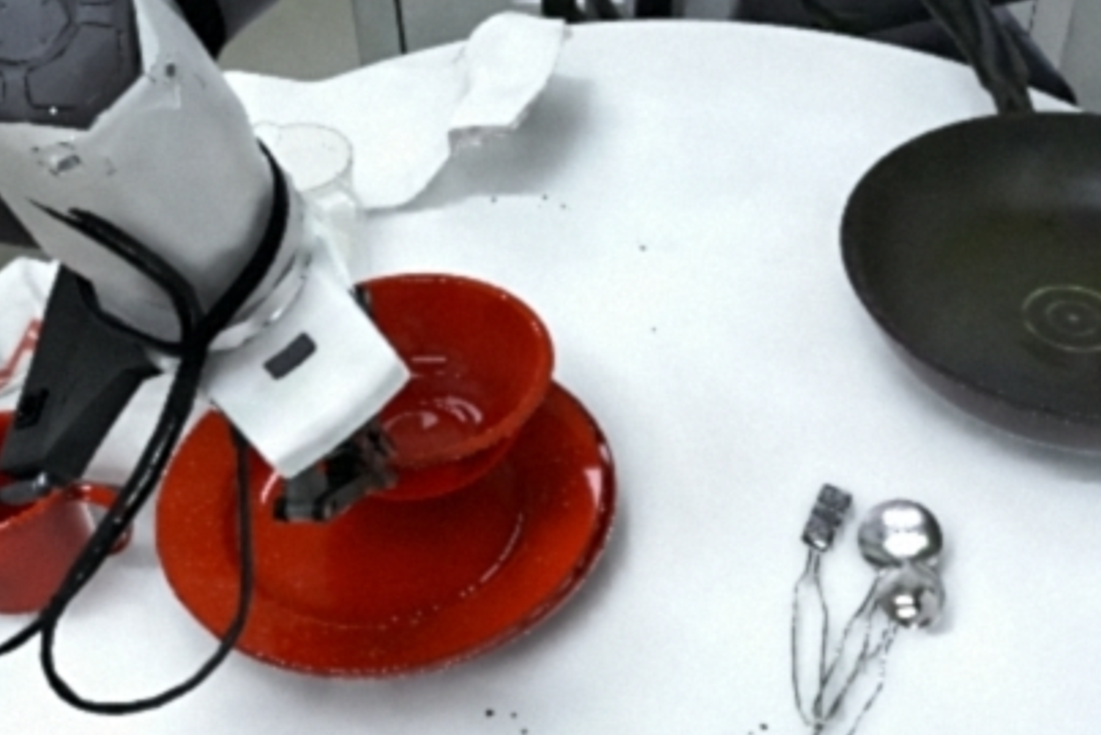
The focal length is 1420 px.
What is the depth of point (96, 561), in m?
0.552
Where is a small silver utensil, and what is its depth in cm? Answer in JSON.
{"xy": [900, 586], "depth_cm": 77.4}
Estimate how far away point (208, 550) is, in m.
0.796
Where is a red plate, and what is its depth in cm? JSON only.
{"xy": [610, 506], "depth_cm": 80.2}
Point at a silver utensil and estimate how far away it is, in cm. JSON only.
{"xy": [870, 528], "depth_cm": 80.6}
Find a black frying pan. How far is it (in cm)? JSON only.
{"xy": [1009, 241], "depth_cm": 99.4}
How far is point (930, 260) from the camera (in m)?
0.983
